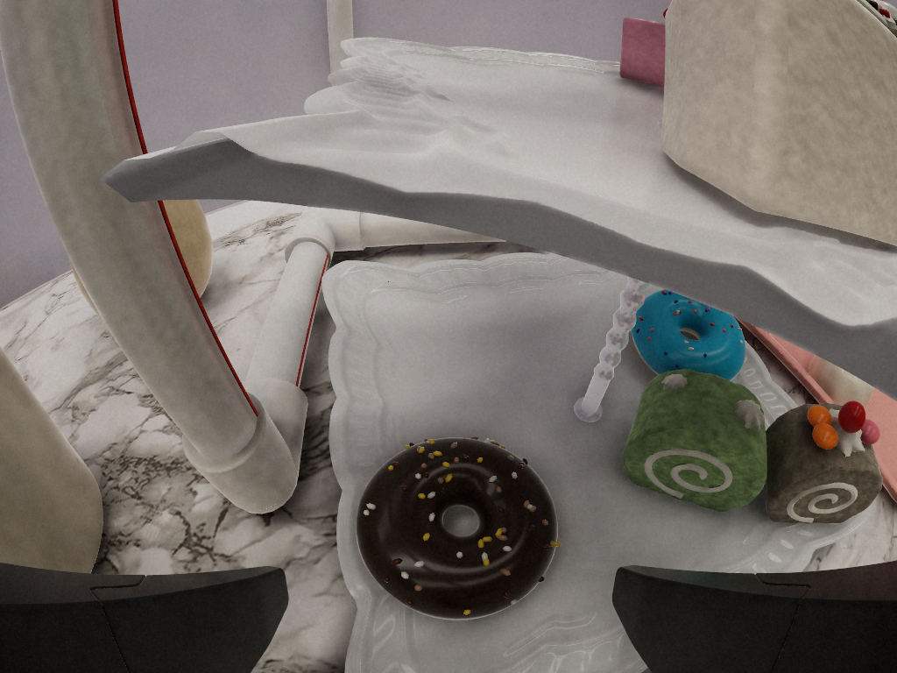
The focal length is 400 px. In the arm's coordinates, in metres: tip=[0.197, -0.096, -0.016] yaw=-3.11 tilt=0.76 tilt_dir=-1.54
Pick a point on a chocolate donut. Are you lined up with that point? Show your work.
Chocolate donut: at (469, 471)
Where the gripper would land if it went straight down: (450, 609)
Offset right in the picture ~ 0.006 m
Offset up in the picture ~ 0.047 m
Picture right, in the arm's axes = (cos(yaw), sin(yaw)) = (cos(-3.11), sin(-3.11)) = (-1.000, -0.032)
Picture up, in the arm's axes = (-sin(yaw), cos(yaw)) = (0.032, -1.000)
Move = offset right * picture right + offset up * picture up = 0.006 * (-1.000, -0.032) + 0.047 * (0.032, -1.000) = (-0.004, -0.047) m
Target = tip + move = (0.197, -0.096) + (-0.004, -0.047) = (0.193, -0.143) m
Distance to move = sqrt((-0.004)**2 + (-0.047)**2) = 0.047 m
Lined up (within 0.02 m)? 0.047 >= 0.02, so no
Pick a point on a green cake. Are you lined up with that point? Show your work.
Green cake: at (705, 419)
Where the gripper would land if it went straight down: (450, 609)
Offset right in the picture ~ 0.092 m
Offset up in the picture ~ 0.051 m
Picture right, in the arm's axes = (cos(yaw), sin(yaw)) = (cos(-3.11), sin(-3.11)) = (-1.000, -0.032)
Picture up, in the arm's axes = (-sin(yaw), cos(yaw)) = (0.032, -1.000)
Move = offset right * picture right + offset up * picture up = 0.092 * (-1.000, -0.032) + 0.051 * (0.032, -1.000) = (-0.090, -0.054) m
Target = tip + move = (0.197, -0.096) + (-0.090, -0.054) = (0.107, -0.150) m
Distance to move = sqrt((-0.090)**2 + (-0.054)**2) = 0.105 m
Lined up (within 0.02 m)? 0.105 >= 0.02, so no
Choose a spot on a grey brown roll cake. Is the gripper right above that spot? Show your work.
Grey brown roll cake: at (836, 471)
Where the gripper would land if it went straight down: (450, 609)
Offset right in the picture ~ 0.142 m
Offset up in the picture ~ 0.017 m
Picture right, in the arm's axes = (cos(yaw), sin(yaw)) = (cos(-3.11), sin(-3.11)) = (-1.000, -0.032)
Picture up, in the arm's axes = (-sin(yaw), cos(yaw)) = (0.032, -1.000)
Move = offset right * picture right + offset up * picture up = 0.142 * (-1.000, -0.032) + 0.017 * (0.032, -1.000) = (-0.141, -0.022) m
Target = tip + move = (0.197, -0.096) + (-0.141, -0.022) = (0.056, -0.118) m
Distance to move = sqrt((-0.141)**2 + (-0.022)**2) = 0.143 m
Lined up (within 0.02 m)? 0.143 >= 0.02, so no
